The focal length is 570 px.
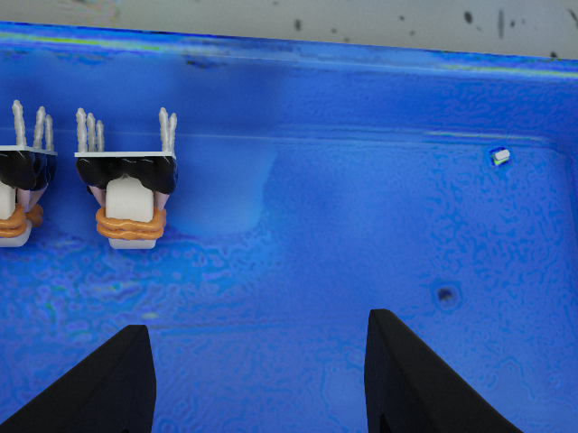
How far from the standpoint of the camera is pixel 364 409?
0.180m

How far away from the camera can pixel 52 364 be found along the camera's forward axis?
0.169 m

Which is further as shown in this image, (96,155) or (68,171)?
(68,171)

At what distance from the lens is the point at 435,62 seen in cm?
18.4

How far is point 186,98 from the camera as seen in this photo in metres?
0.184

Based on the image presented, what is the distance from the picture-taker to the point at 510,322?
0.195 meters

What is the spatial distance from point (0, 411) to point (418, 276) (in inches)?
5.30

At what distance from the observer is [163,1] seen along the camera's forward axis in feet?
0.693

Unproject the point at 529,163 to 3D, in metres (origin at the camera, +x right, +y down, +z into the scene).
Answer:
(0.089, -0.020, 0.213)

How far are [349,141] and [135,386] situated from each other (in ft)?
0.462

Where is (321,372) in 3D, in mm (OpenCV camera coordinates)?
(10, 49, 181)

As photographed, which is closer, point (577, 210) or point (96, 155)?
point (96, 155)

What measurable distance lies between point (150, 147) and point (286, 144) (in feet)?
0.152

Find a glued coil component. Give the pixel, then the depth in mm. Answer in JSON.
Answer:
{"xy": [117, 183], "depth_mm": 161}

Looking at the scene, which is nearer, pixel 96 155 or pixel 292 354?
pixel 96 155

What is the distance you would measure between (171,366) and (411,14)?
16.0cm

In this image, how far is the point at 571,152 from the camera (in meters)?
0.213

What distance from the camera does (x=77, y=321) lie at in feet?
0.569
